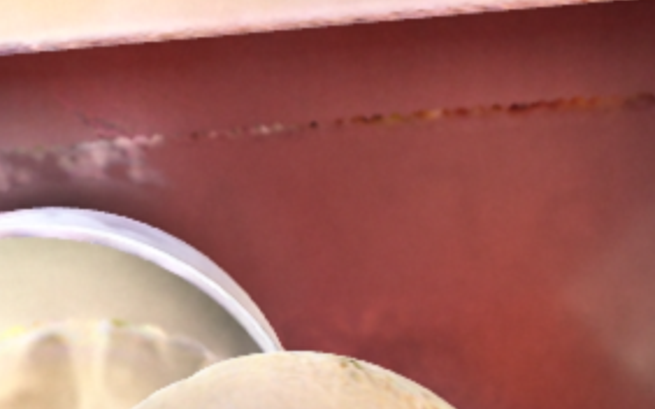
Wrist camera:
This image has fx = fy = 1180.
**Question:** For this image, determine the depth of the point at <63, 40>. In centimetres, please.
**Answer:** 28.2 centimetres.

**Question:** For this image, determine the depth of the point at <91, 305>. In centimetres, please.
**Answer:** 30.1 centimetres.

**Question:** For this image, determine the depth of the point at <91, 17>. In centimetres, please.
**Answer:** 28.1 centimetres.

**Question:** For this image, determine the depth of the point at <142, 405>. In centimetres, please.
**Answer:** 14.6 centimetres.

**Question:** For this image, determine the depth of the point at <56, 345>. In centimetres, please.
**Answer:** 30.1 centimetres.

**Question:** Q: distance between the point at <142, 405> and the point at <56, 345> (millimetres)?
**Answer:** 163 millimetres.

